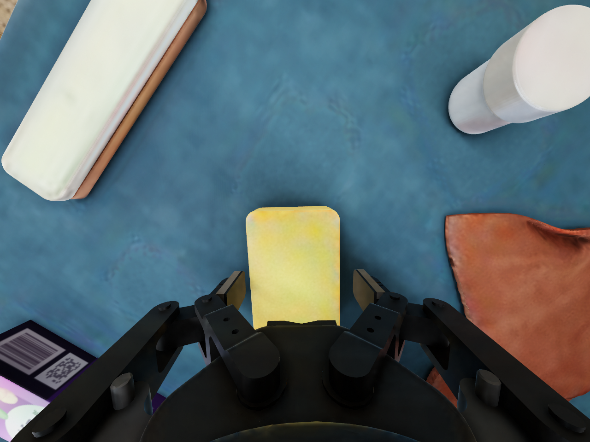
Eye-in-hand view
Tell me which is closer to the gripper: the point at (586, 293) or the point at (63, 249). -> The nearer one: the point at (63, 249).
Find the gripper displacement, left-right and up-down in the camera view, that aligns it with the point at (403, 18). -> Move the gripper 8.1 centimeters to the right and 20.5 centimeters up.
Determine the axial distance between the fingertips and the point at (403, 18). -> 1.9 centimeters forward.
